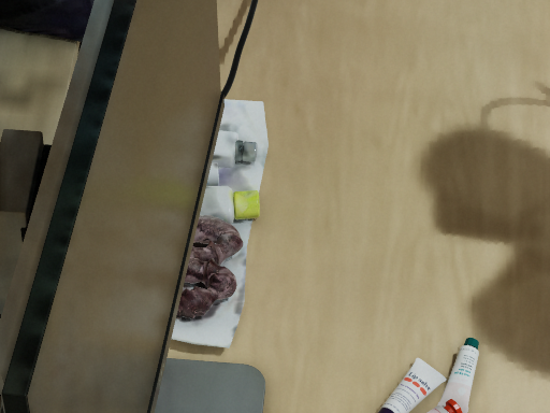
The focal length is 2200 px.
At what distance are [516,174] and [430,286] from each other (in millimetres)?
146

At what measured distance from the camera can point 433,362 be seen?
1.774m

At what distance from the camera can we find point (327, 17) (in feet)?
6.640

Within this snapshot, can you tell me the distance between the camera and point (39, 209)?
1.272 m

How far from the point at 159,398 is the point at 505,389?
27.6 centimetres

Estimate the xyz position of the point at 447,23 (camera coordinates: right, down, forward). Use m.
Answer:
(0.158, -0.168, 2.021)

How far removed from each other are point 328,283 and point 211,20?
11.67 inches

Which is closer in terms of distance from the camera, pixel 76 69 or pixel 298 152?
pixel 76 69

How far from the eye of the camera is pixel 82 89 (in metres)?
1.308

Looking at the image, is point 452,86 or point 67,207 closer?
point 67,207

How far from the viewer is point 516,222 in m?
1.869

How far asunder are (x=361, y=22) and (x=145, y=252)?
2.061ft

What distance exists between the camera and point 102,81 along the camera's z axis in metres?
1.274

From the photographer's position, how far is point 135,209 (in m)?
1.394

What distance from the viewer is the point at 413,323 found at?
1800 millimetres

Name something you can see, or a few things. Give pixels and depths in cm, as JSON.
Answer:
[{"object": "white lip salve tube", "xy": [411, 386], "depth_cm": 174.2}, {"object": "purple scrunchie", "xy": [189, 302], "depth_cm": 178.1}]

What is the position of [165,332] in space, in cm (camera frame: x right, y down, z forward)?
(-7.8, 9.0, 157.0)

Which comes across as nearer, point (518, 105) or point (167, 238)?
point (167, 238)
